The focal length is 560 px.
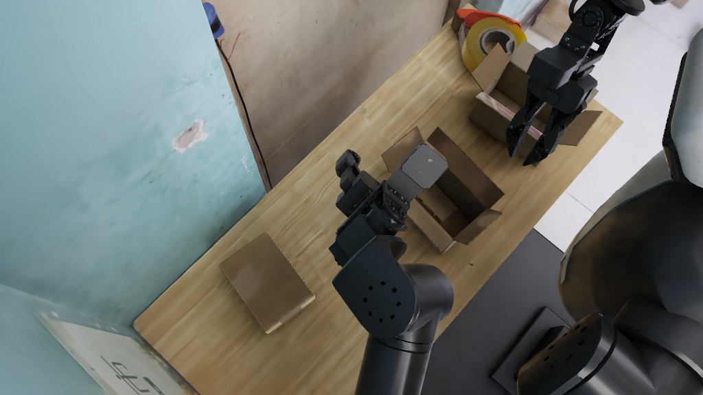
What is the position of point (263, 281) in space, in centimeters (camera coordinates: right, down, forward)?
(-15.7, 15.0, 99.9)

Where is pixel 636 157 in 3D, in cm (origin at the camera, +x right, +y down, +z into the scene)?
(102.3, -14.4, 201.4)

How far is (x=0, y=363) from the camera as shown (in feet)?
1.547

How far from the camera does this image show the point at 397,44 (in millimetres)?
1599

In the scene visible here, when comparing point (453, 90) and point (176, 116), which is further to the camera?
point (453, 90)

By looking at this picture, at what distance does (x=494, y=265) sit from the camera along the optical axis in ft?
3.642

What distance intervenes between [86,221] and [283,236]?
18.30 inches

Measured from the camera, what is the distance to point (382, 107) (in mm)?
1209

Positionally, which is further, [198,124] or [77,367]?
[198,124]

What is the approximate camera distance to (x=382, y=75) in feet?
5.539

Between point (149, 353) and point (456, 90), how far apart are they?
2.665 feet

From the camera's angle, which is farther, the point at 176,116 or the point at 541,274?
the point at 541,274

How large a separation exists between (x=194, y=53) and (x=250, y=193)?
47.2 cm

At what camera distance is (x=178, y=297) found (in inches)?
42.35

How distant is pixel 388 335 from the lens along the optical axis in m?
0.582

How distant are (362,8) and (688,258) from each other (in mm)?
937

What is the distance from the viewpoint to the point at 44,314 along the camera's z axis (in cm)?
69.3
